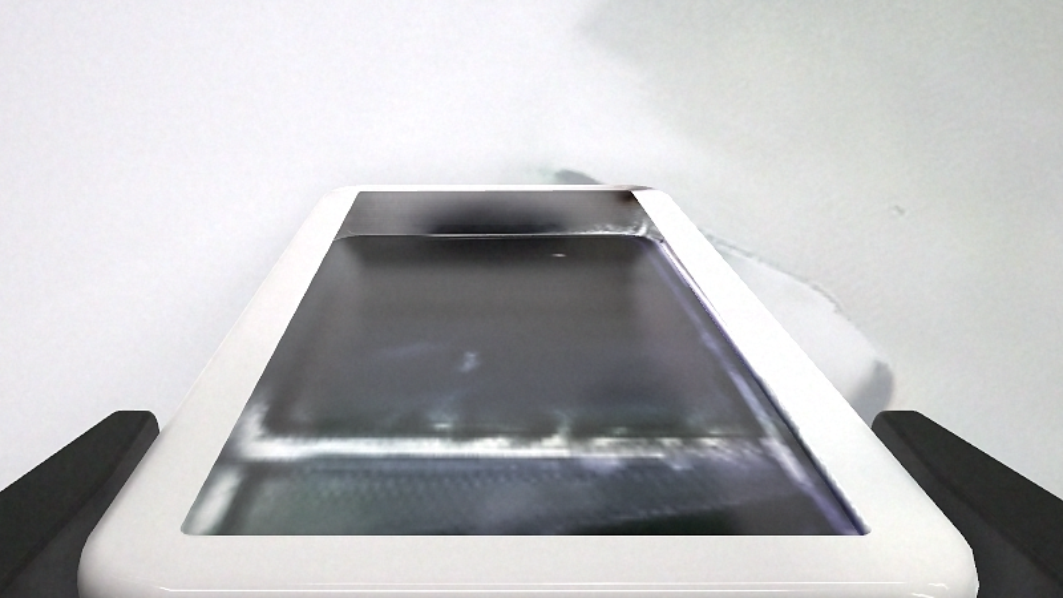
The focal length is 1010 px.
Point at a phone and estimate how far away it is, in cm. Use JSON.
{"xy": [417, 545], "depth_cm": 8.6}
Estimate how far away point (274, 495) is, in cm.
11.9
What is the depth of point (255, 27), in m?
0.28
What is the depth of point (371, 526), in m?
0.11
